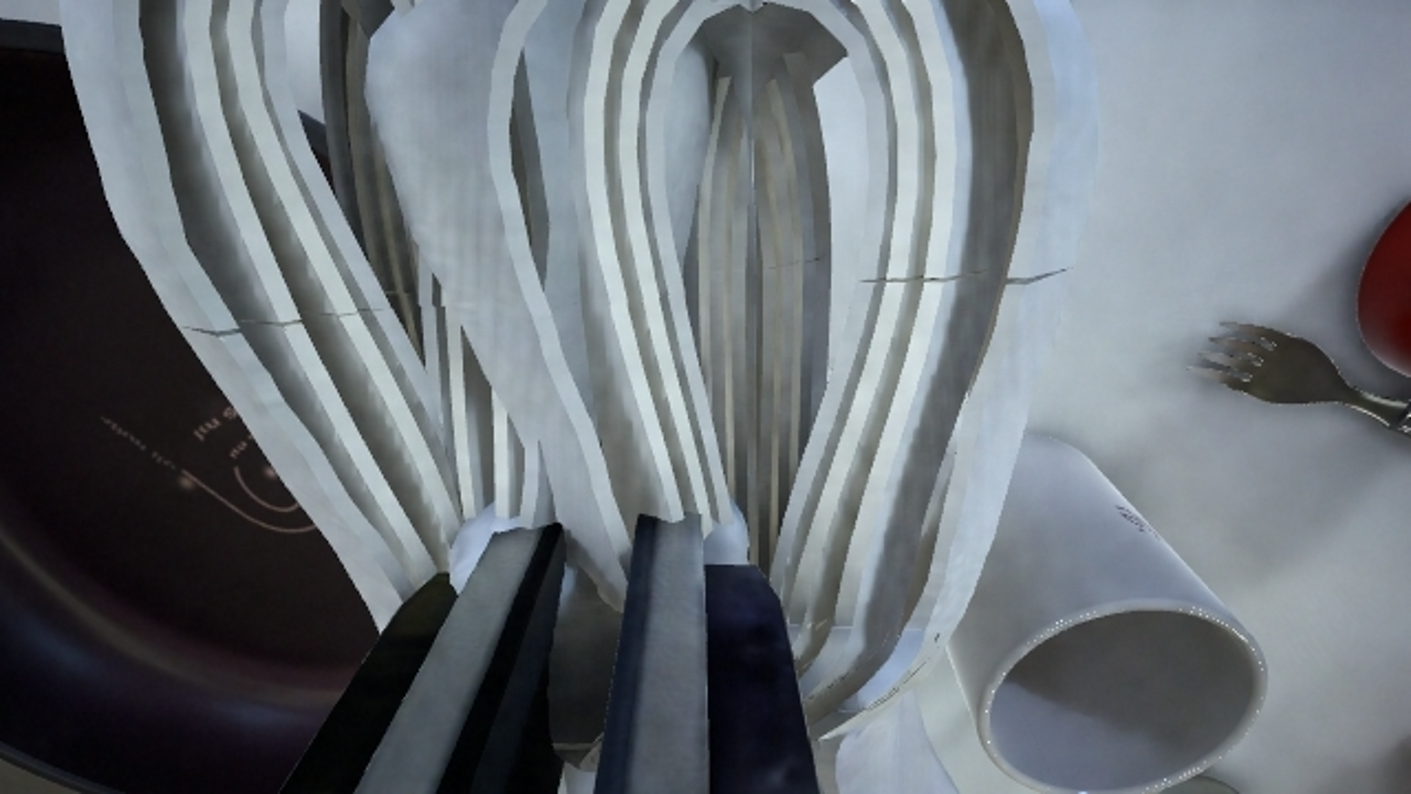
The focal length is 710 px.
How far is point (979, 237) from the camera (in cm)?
6.0
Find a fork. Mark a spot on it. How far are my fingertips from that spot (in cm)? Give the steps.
Where the fingertips would meet: at (617, 593), depth ~ 7.6 cm
Fork: at (1293, 362), depth ~ 26.1 cm
Ahead = object depth - fingertip depth = 26.1 - 7.6 = 18.5 cm
Right of the fingertips ~ 22.7 cm
Down from the fingertips ~ -3.4 cm
Distance = sqrt(ahead**2 + right**2 + down**2) = sqrt(18.5**2 + 22.7**2 + (-3.4)**2) = 29.5 cm
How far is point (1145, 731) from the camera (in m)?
0.23
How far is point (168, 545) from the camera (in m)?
0.31
